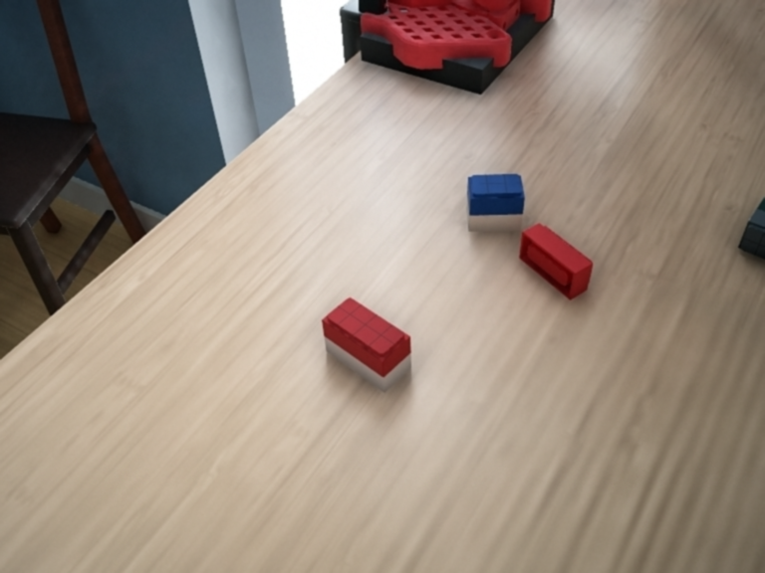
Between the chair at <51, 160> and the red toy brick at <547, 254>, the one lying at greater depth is the chair.
